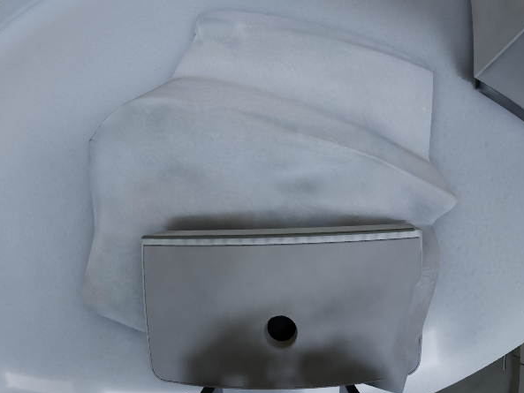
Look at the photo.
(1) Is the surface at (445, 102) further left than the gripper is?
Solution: nope
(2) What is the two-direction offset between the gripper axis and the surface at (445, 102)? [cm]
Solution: Aligning the claw with the surface at (445, 102) in the gripper's frame takes 14.9 centimeters to the right and 22.7 centimeters up.
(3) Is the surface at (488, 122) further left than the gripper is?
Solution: nope
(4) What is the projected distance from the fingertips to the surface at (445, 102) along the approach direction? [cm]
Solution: About 0.7 centimeters along the axis.
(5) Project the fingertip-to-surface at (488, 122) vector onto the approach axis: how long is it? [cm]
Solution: About 0.6 centimeters, forward only.
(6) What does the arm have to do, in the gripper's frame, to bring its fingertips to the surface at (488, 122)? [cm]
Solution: You'd move 19.9 centimeters to the right, 21.3 centimeters up and 0.6 centimeters forward.
